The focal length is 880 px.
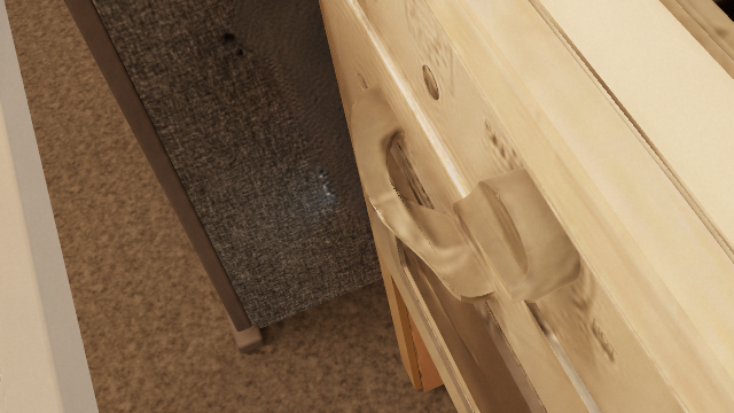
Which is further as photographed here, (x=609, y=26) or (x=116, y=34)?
(x=116, y=34)

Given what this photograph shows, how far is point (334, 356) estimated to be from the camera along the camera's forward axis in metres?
0.93

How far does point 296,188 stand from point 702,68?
63.1 centimetres

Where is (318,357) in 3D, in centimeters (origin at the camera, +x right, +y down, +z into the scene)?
(-5.2, 16.0, 93.1)

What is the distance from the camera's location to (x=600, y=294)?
236mm

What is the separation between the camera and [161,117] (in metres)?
0.70

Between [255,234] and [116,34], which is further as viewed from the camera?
[255,234]

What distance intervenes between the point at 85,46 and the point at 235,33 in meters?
0.68

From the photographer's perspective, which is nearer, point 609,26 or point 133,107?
point 609,26

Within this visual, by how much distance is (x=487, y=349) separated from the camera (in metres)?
0.42

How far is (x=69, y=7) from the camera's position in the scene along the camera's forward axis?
0.61 metres

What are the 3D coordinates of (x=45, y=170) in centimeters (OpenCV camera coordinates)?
(-41.8, -4.7, 113.8)

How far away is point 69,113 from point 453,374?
83.3 cm

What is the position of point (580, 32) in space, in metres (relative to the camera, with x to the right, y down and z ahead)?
(0.053, -0.043, 0.216)

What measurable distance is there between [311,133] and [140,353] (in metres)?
0.35

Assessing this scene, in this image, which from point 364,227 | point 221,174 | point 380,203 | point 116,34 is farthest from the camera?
point 364,227

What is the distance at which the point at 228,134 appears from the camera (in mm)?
743

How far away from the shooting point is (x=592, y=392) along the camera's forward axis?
0.28 meters

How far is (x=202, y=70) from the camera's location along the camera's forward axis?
2.252 ft

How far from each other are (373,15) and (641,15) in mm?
180

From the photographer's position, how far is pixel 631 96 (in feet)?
0.66

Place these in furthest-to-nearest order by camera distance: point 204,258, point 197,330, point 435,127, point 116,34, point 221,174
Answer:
point 197,330, point 204,258, point 221,174, point 116,34, point 435,127

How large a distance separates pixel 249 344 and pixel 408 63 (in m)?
0.63
